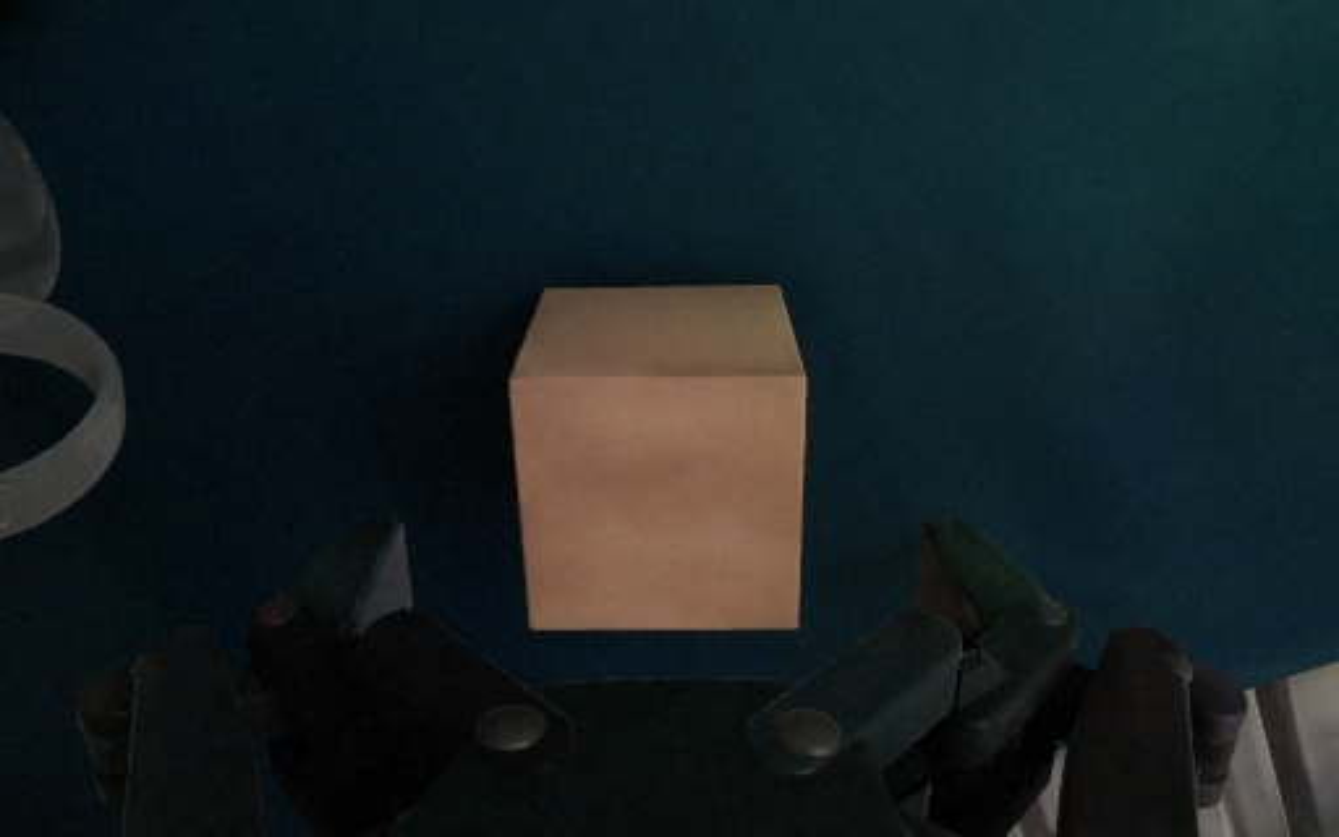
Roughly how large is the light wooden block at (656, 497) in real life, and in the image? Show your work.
True span ≈ 8.1 cm
Edges: (656, 287), (656, 630)
Apparent span = 630 - 287 = 343 px
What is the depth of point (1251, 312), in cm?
26.2
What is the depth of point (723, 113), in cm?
24.3
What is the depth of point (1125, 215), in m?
0.25
